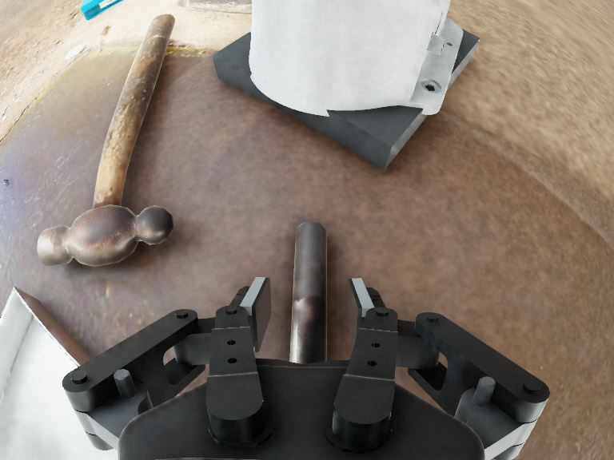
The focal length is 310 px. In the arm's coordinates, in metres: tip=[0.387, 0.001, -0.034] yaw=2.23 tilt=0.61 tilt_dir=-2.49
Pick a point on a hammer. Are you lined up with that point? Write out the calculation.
Hammer: pixel (89, 234)
Going straight down, the gripper lands at: (308, 301)
Error right in the picture: about -0.135 m
Error up in the picture: about 0.030 m
Picture right, in the arm's axes = (cos(yaw), sin(yaw)) = (cos(2.23), sin(2.23)) = (-0.612, 0.790)
Picture up, in the arm's axes = (-sin(yaw), cos(yaw)) = (-0.790, -0.612)
Move = error right * picture right + error up * picture up = -0.135 * (-0.612, 0.790) + 0.030 * (-0.790, -0.612) = (0.059, -0.125) m
New position = tip + move = (0.387, 0.001) + (0.059, -0.125) = (0.446, -0.124) m
Length of the move = sqrt(0.059^2 + (-0.125)^2) = 0.138 m
Lined up (within 0.02 m)? 0.138 >= 0.02, so no
